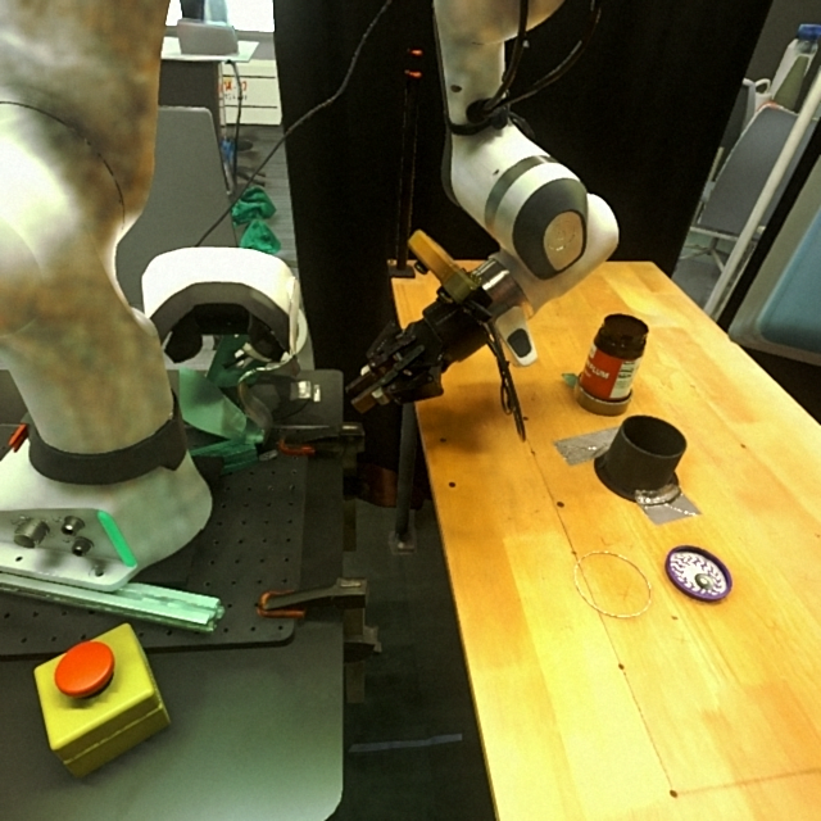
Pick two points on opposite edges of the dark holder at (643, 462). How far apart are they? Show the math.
Physical size ≈ 11.4 cm
Edge pixels: (618, 496), (672, 424)
Size in the image = √((672 - 618)² + (496 - 424)²) = 90 px
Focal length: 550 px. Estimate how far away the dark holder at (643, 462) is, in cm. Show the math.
Depth = focal length × physical size / size in the image = 550 × 11.4 / 90 = 69.7 cm
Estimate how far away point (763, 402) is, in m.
0.856
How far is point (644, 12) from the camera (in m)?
0.983
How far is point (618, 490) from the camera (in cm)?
68.7
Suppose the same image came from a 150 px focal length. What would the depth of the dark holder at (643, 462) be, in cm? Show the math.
Depth = focal length × physical size / size in the image = 150 × 11.4 / 90 = 19.0 cm
